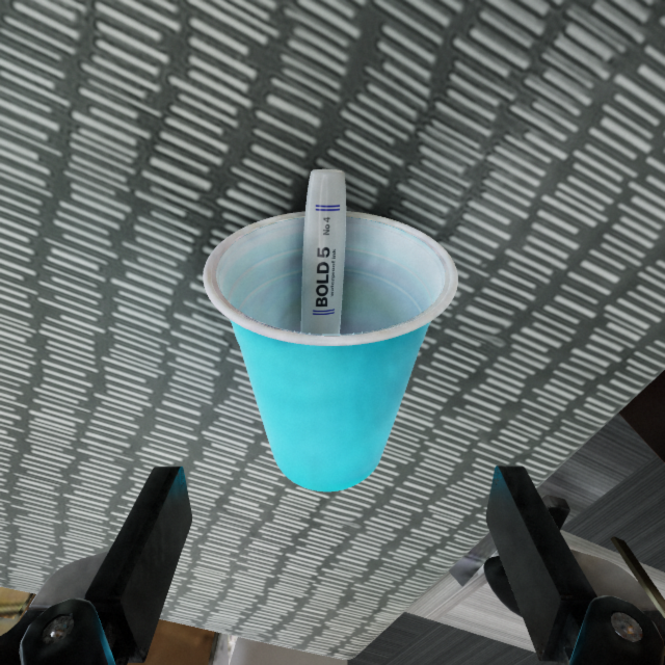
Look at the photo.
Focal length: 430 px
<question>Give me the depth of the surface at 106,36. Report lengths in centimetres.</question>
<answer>17.1 cm</answer>
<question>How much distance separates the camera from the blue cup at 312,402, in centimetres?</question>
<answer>16.5 cm</answer>
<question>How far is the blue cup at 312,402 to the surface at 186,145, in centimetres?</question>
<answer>12.7 cm</answer>
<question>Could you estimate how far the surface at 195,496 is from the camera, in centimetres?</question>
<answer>31.2 cm</answer>
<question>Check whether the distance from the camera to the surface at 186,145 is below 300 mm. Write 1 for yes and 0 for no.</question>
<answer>1</answer>
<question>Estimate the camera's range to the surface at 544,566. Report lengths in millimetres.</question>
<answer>89 mm</answer>
